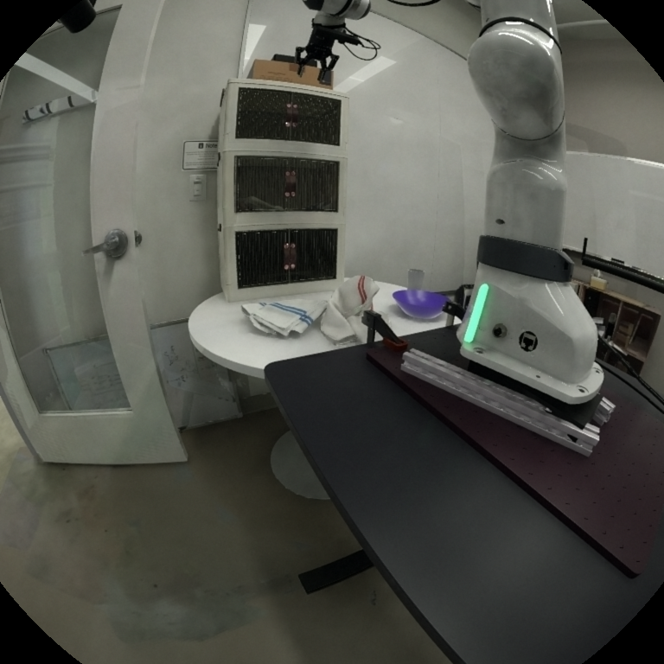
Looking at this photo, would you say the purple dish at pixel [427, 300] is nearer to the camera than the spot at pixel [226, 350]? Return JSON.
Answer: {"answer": false}
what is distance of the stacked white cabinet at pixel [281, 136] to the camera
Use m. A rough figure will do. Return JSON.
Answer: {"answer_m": 0.83}
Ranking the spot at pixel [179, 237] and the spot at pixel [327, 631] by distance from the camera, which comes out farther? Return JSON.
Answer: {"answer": "spot at pixel [179, 237]"}
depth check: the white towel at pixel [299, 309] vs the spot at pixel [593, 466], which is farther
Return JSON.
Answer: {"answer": "white towel at pixel [299, 309]"}
